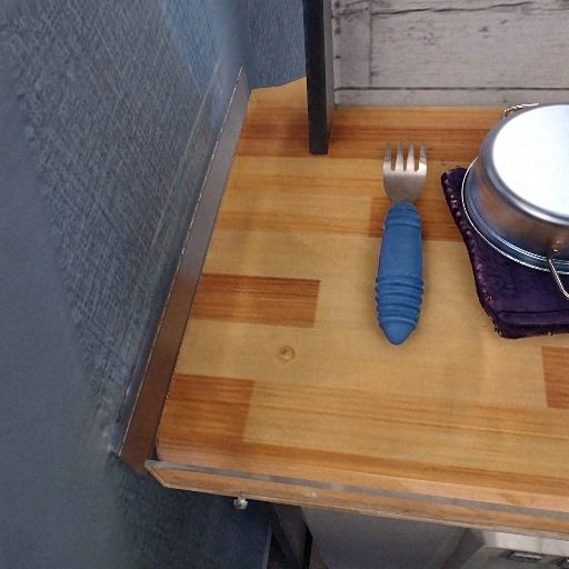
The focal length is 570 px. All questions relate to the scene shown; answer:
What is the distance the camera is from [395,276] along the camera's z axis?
0.903 ft

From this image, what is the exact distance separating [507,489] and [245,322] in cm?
14.0

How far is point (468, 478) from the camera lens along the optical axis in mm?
233

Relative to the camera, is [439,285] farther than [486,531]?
No

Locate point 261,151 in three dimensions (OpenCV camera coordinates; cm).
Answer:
(-1.4, -8.3, 35.5)

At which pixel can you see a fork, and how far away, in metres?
(397, 269), 0.278 metres

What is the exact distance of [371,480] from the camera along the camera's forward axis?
237 millimetres

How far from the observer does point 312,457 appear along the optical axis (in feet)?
0.804

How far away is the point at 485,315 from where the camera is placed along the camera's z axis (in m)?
0.274

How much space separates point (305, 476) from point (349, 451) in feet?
0.072

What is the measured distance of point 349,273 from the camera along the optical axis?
296mm

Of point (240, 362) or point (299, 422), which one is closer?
point (299, 422)

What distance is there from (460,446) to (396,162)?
0.169 meters

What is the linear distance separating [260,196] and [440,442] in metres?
0.172

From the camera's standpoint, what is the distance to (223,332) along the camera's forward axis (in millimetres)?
285

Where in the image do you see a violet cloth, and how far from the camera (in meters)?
(535,298), 0.263 meters

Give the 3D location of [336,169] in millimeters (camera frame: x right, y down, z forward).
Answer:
(31, -69, 339)

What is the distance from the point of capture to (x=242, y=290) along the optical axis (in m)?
0.298

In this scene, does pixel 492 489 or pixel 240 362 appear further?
pixel 240 362
